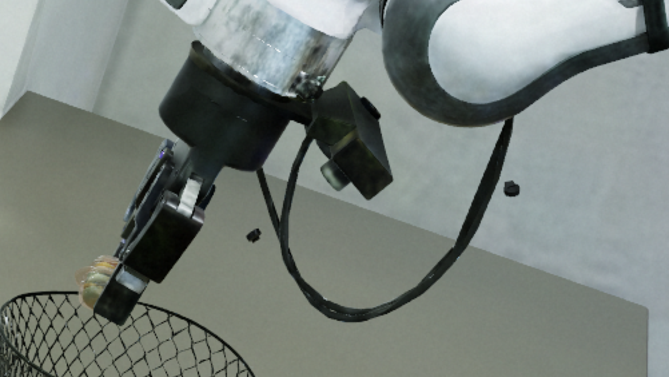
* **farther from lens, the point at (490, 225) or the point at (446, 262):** The point at (490, 225)
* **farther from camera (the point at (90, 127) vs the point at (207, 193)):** The point at (90, 127)
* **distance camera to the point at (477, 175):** 345 cm
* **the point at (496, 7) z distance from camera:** 185 cm
